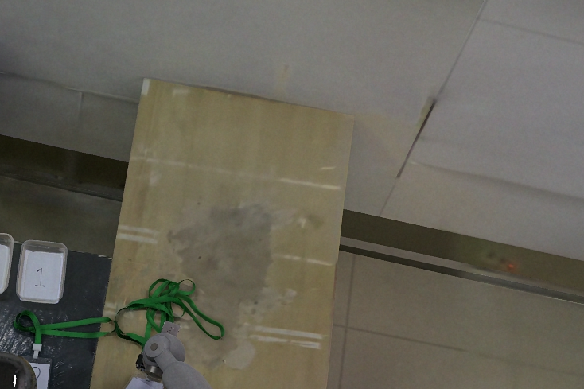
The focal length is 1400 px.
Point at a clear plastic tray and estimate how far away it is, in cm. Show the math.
Pixel: (45, 259)
Edge pixels: (18, 269), (65, 274)
Apparent size = √((65 − 18)² + (274 − 269)²) = 47 px
Actual size ≈ 11.8 cm
Distance = focal length × actual size / apparent size = 1400 × 11.8 / 47 = 351.5 cm
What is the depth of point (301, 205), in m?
3.925
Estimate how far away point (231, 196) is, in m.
3.885
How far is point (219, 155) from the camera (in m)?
3.942
